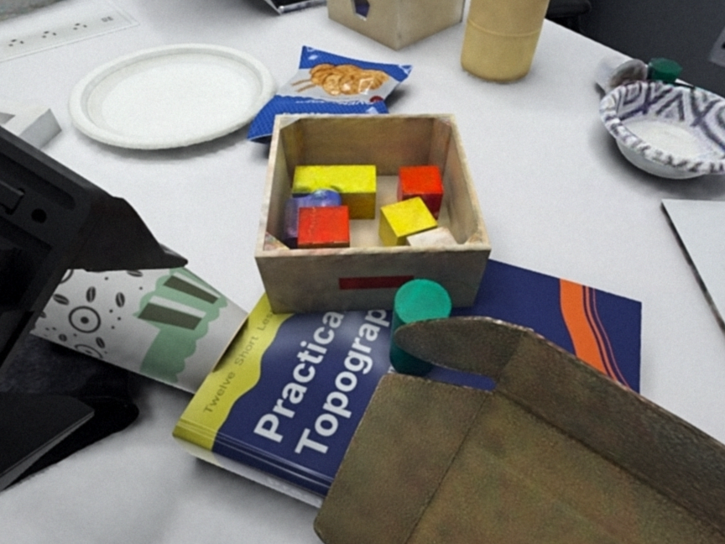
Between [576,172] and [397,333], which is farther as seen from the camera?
[576,172]

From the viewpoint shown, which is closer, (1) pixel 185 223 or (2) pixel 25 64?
(1) pixel 185 223

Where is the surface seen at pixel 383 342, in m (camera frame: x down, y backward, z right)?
(0.044, -0.277, 0.013)

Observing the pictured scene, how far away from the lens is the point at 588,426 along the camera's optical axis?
135 millimetres

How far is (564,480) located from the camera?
147 millimetres

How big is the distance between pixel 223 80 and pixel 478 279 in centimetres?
43.3

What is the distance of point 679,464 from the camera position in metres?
0.121

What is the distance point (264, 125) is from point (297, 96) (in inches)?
2.56

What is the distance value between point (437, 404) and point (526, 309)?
0.153 m

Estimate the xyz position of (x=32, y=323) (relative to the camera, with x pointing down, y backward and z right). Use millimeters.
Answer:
(12, -113, -80)

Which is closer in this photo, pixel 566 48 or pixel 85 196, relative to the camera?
pixel 85 196

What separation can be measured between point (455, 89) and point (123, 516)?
52.2 centimetres

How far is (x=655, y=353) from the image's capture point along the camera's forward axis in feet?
1.043

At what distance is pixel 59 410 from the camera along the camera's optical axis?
185mm

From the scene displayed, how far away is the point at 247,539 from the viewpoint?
0.822ft

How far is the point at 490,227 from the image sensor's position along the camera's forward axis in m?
0.398

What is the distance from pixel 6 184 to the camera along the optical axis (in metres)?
0.107
